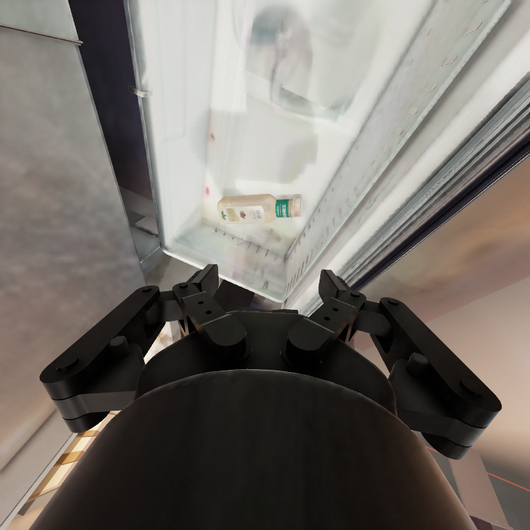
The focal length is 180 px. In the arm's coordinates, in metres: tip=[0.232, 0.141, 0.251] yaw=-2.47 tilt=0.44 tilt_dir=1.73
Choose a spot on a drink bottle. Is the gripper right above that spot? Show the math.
Drink bottle: at (266, 211)
Spot straight below the gripper: (306, 172)
Gap right in the picture ≈ -0.071 m
Gap up in the picture ≈ -0.074 m
Picture right, in the arm's axes = (cos(yaw), sin(yaw)) = (cos(-2.47), sin(-2.47)) = (-0.783, -0.622)
Picture up, in the arm's axes = (-sin(yaw), cos(yaw)) = (0.622, -0.783)
Move = gap right × picture right + gap up × picture up = -0.071 × (-0.783, -0.622) + (-0.074) × (0.622, -0.783) = (0.010, 0.102) m
Target = tip + move = (0.232, 0.141) + (0.010, 0.102) = (0.242, 0.243) m
Length of the move = √(0.010² + 0.102²) = 0.102 m
Lined up (within 0.02 m)? 0.102 ≥ 0.02, so no
